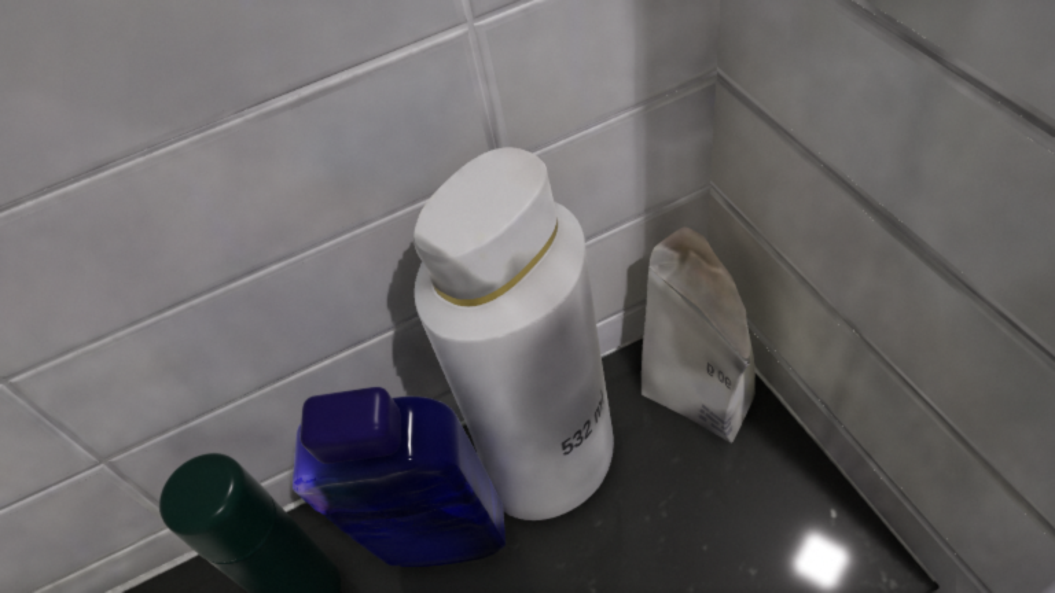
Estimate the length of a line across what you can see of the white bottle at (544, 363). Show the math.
True size ≈ 7.1 cm
Opposite edges: (456, 401), (598, 341)
Size in the image = sqrt((598 - 456)^2 + (401 - 341)^2) = 154 px
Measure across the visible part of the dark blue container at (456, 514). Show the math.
True size ≈ 7.4 cm
Opposite edges: (320, 512), (481, 465)
Size in the image = sqrt((481 - 320)^2 + (512 - 465)^2) = 168 px
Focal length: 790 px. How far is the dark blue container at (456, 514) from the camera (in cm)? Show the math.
Distance = focal length * true size / size in the image = 790 * 7.4 / 168 = 34.8 cm
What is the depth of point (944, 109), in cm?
26.0
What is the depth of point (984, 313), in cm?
28.5
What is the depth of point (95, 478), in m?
0.39
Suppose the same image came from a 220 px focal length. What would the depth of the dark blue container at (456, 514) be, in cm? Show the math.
Distance = focal length * true size / size in the image = 220 * 7.4 / 168 = 9.7 cm
